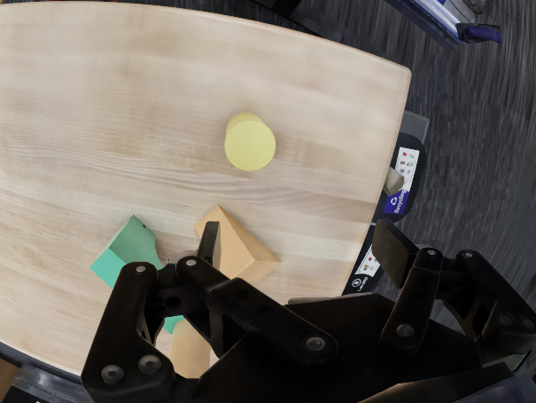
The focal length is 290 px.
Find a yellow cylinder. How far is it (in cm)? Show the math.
Pixel: (249, 150)
Edge pixels: (229, 161), (265, 124)
Apparent size = √((265 − 229)² + (161 − 124)²) = 52 px
Actual size ≈ 3.8 cm
Distance from the camera = focal length × actual size / apparent size = 290 × 3.8 / 52 = 21.2 cm
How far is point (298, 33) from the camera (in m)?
0.265
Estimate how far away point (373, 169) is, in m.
0.304
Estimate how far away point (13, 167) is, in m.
0.288
